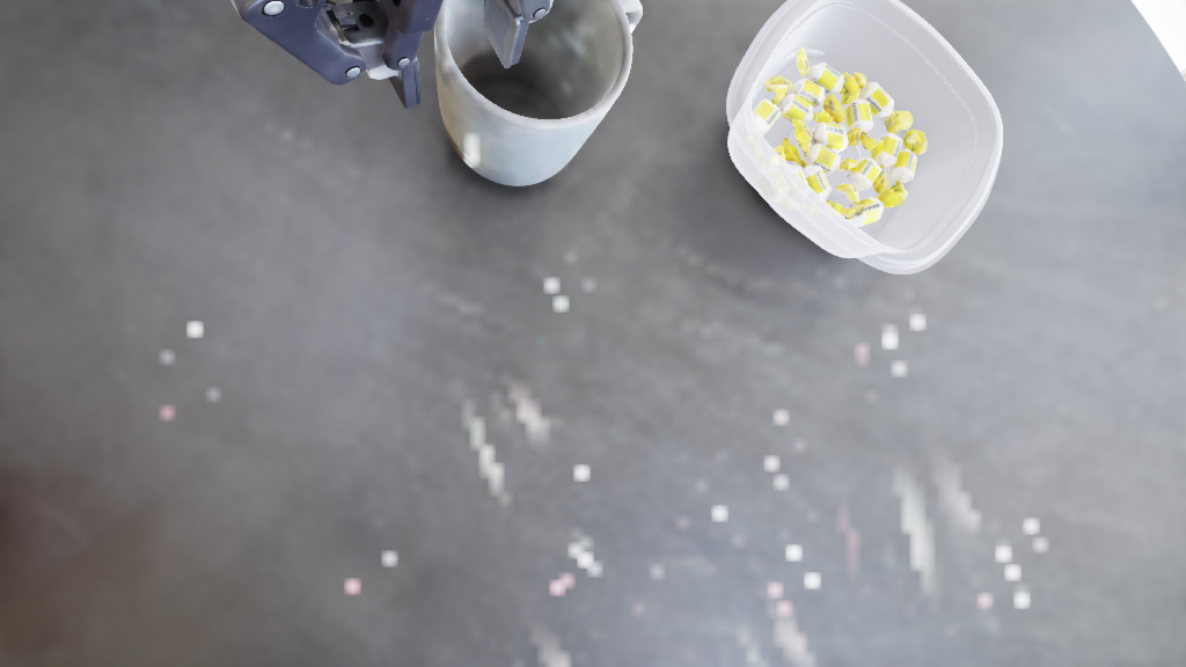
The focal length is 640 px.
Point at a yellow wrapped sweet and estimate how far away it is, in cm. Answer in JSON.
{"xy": [883, 100], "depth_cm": 44.2}
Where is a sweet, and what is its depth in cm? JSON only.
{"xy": [820, 73], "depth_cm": 43.4}
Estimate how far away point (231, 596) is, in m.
0.312
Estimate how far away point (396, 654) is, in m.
0.327
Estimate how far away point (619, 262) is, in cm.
39.2
